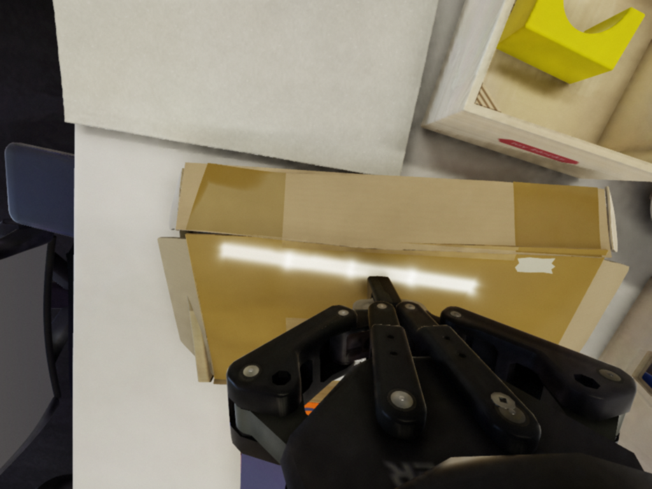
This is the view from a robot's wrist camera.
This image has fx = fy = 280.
Prompt: If I drew a straight line from the surface at (x=91, y=401) to the surface at (x=283, y=459), how long would it be? Round it. Say it as you would aloud.
Response: Twelve inches.

Prompt: between the surface at (x=91, y=401) and the surface at (x=311, y=176) which is further from camera
Response: The surface at (x=91, y=401).

Prompt: Can you tell how far the yellow block at (x=564, y=54) is from the camera? Round it. Say it as you would aloud.
Response: Six inches.

Prompt: Need depth of the surface at (x=167, y=277) from the camera. Round it. Say it as you would aloud.
Response: Eight inches.

Prompt: The surface at (x=25, y=205) further away than the surface at (x=283, y=459)?
Response: Yes.

Prompt: Is the distance from the camera to the surface at (x=276, y=346) greater than the distance to the surface at (x=214, y=86)?
Response: No.

Prompt: What is the distance between the yellow block at (x=564, y=54) and the surface at (x=167, y=277), measured point to point? Round it. Say it as you would aloud.
Response: Eleven inches.

Prompt: What's the length of the vector from the surface at (x=214, y=86) to the surface at (x=311, y=176)? Round it. Say it as you would aloud.
Response: Four inches.

